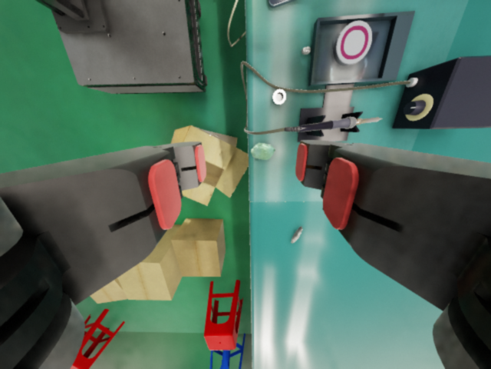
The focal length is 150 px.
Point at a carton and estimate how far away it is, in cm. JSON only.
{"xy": [204, 255], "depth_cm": 115.1}
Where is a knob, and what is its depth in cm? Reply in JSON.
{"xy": [419, 105], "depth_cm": 28.1}
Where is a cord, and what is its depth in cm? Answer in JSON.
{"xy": [266, 81], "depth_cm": 32.1}
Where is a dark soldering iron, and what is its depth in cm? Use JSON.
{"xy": [351, 121], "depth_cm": 28.2}
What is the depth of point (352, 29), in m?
0.274
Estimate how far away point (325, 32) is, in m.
0.289
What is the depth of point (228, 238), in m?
1.444
